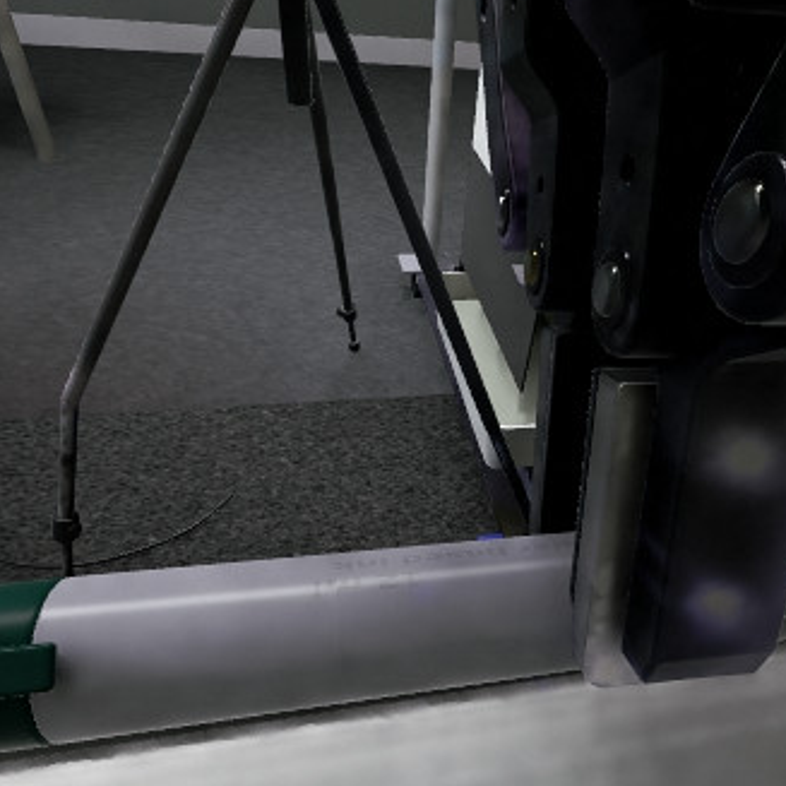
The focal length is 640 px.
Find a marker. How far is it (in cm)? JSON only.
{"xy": [503, 602], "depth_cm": 7.3}
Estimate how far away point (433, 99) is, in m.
1.207
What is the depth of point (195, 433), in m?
1.093
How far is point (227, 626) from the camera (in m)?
0.067
